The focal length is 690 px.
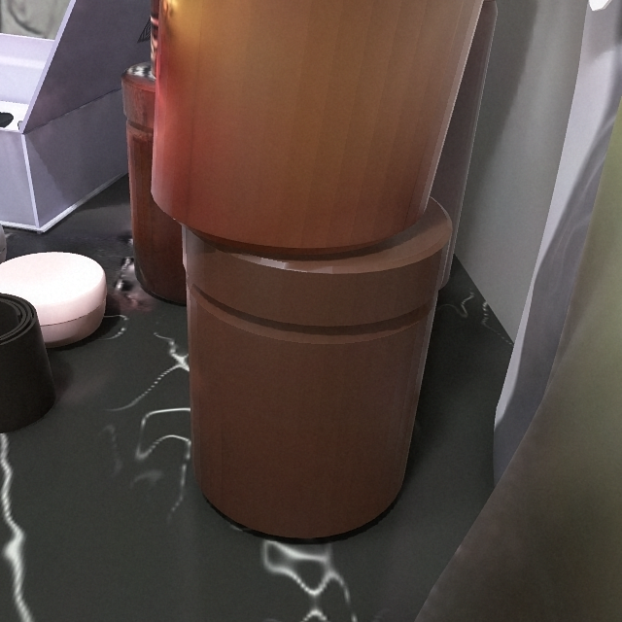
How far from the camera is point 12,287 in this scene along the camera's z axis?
29.1 cm

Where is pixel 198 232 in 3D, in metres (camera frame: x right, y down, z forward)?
(-0.028, -0.020, 0.173)

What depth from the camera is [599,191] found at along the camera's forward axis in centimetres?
9.9

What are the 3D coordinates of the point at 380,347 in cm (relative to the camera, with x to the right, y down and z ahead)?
(1.8, 1.0, 18.3)

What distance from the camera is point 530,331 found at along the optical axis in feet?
0.716

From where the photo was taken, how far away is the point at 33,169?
376mm

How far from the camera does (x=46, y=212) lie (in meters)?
0.395

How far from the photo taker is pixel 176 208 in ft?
0.567

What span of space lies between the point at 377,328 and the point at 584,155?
0.086 meters

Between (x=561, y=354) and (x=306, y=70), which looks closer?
(x=561, y=354)

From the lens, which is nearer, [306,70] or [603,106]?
[306,70]

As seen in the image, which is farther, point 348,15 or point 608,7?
point 608,7

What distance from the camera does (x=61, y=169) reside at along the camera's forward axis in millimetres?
403

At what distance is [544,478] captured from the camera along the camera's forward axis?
0.068 meters

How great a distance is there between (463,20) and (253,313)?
8.4 cm

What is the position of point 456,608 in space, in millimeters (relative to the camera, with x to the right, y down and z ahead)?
(17, 35, 80)

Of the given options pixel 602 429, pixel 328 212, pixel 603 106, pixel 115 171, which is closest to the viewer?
pixel 602 429

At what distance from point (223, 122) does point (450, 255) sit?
0.221 meters

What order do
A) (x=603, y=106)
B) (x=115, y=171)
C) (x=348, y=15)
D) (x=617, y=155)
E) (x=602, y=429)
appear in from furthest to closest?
(x=115, y=171)
(x=603, y=106)
(x=348, y=15)
(x=617, y=155)
(x=602, y=429)

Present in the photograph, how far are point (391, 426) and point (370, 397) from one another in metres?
0.017

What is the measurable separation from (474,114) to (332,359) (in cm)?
18.5

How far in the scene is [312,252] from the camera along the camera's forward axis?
0.555ft

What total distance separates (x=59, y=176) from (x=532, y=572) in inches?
15.43
